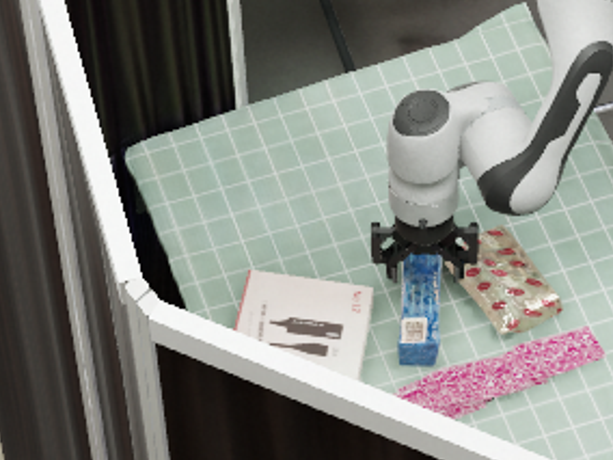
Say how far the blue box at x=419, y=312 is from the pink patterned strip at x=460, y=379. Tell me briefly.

Best guess: 0.10 m.

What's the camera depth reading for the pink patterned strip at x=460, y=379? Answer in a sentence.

Its depth is about 4.27 m.

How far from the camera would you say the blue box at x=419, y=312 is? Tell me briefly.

About 4.29 m from the camera.

